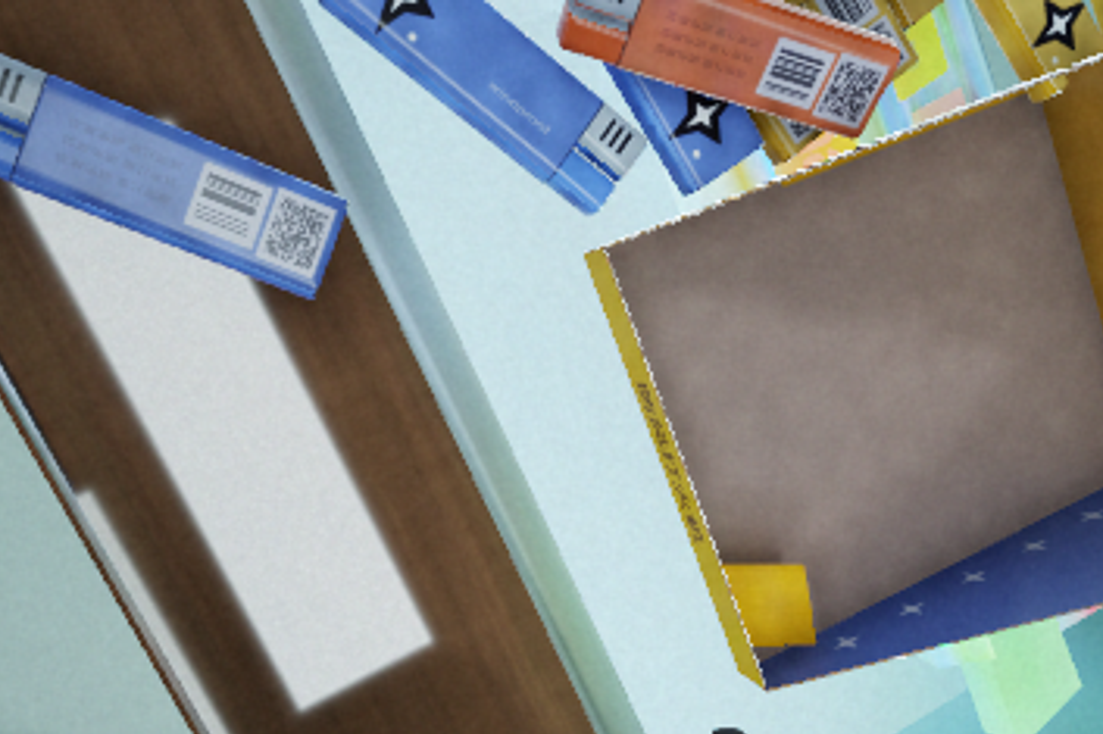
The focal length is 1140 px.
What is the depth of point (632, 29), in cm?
26.7
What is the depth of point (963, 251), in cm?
33.2
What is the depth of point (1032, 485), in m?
0.348
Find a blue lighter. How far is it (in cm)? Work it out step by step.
Pixel: (126, 182)
Endpoints: (120, 227), (163, 122)
Apparent size = sqrt((163 - 120)**2 + (227 - 122)**2) = 113 px
True size ~ 2.5 cm
Distance from the camera = focal length * true size / apparent size = 1140 * 2.5 / 113 = 25.2 cm
